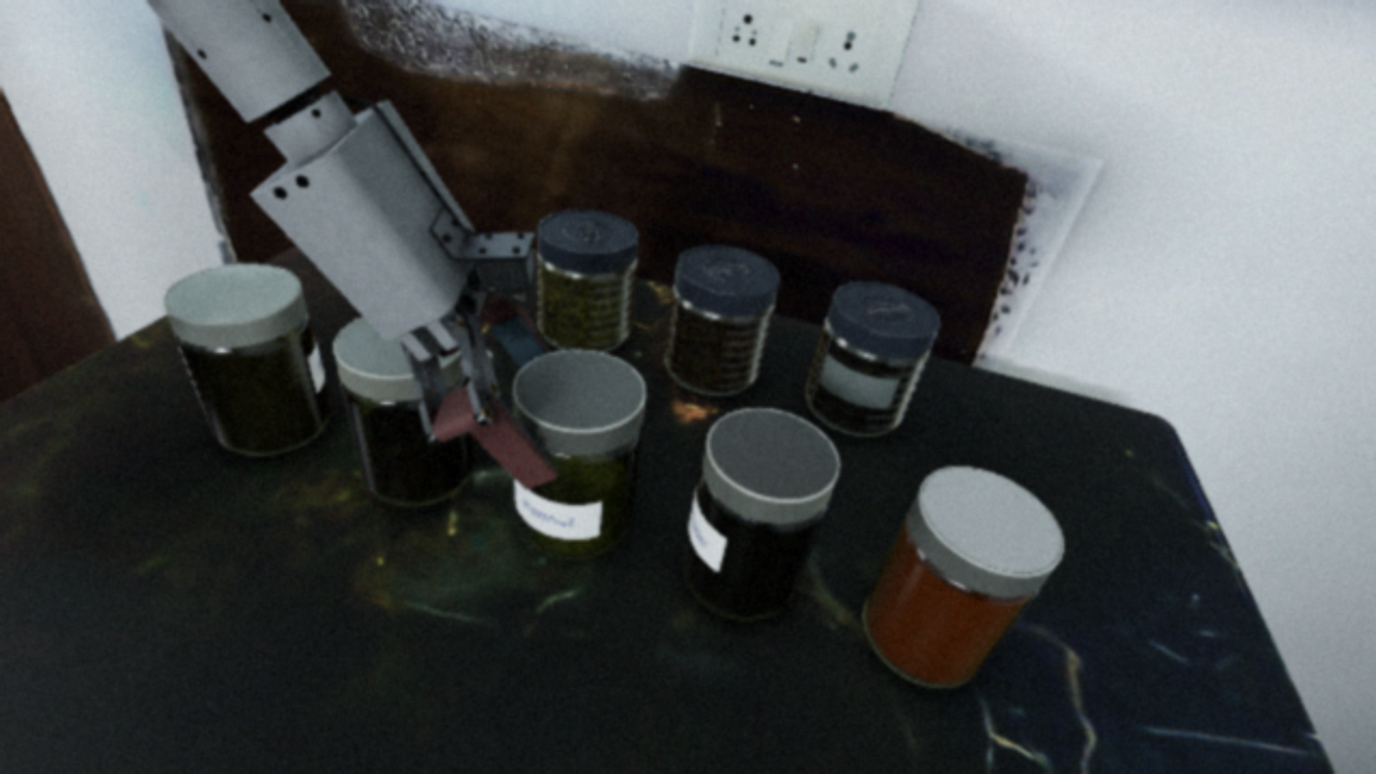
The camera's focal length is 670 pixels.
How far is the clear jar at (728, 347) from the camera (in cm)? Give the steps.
True span ≈ 8.6 cm
Edges: (666, 334), (763, 355)
Apparent span = √((763 − 666)² + (355 − 334)²) = 99 px
Distance from the camera = focal length × true span / apparent span = 670 × 8.6 / 99 = 58.2 cm
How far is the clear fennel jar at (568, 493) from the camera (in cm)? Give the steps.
True span ≈ 7.2 cm
Edges: (516, 493), (634, 493)
Apparent span = 634 − 516 = 118 px
Distance from the camera = focal length × true span / apparent span = 670 × 7.2 / 118 = 40.9 cm
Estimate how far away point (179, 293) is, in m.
0.427
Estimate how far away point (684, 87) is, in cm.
77.7
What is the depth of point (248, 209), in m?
1.076
